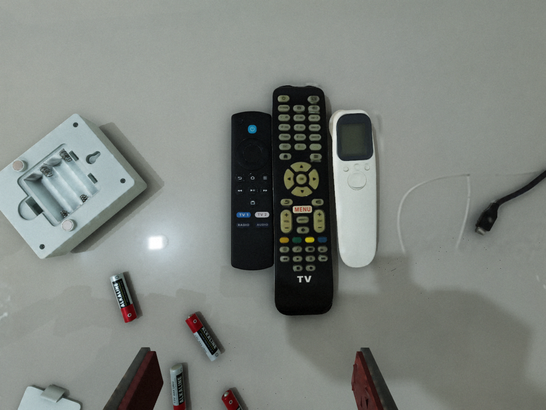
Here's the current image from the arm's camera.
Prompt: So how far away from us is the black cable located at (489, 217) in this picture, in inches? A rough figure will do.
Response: 9in.

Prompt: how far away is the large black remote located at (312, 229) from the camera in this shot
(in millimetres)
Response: 209mm.

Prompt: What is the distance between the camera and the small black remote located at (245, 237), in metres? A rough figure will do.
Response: 0.21m.

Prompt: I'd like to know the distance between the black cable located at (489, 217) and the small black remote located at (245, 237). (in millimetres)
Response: 231mm.

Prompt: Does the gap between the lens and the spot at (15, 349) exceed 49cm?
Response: No.

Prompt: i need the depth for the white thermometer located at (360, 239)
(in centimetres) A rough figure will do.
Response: 21cm.

